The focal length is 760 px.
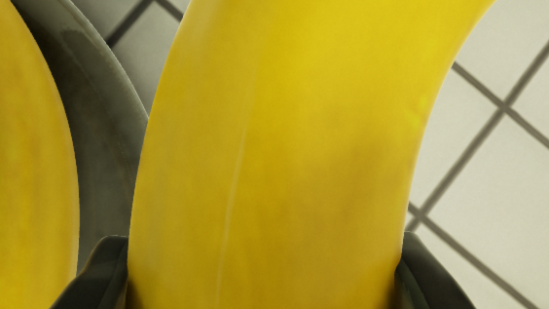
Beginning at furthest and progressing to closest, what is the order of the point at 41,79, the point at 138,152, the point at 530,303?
the point at 530,303
the point at 138,152
the point at 41,79

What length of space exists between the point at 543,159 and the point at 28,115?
0.460ft

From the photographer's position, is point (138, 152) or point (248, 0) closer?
point (248, 0)

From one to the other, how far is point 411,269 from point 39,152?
0.089m

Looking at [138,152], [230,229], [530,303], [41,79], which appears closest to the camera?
[230,229]

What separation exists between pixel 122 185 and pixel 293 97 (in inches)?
4.42

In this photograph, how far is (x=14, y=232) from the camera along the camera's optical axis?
0.494 feet

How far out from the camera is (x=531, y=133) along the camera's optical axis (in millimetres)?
216

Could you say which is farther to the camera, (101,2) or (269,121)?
(101,2)

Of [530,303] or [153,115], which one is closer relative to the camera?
[153,115]

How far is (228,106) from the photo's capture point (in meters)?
0.090

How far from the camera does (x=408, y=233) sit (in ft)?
0.365

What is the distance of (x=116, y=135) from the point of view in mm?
191

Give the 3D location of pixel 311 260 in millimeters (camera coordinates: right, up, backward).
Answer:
(4, -12, -88)

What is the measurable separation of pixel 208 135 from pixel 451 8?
3.6 centimetres

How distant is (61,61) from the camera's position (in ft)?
0.629

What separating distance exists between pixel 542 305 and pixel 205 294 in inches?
6.00

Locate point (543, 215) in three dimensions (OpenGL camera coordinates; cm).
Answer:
(7.6, -1.7, -21.6)

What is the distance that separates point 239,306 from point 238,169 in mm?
16

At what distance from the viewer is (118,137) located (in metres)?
0.191

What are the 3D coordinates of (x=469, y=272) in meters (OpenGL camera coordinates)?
(0.054, -0.033, -0.212)

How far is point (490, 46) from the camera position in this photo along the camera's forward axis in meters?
0.217

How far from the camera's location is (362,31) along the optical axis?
0.297 ft
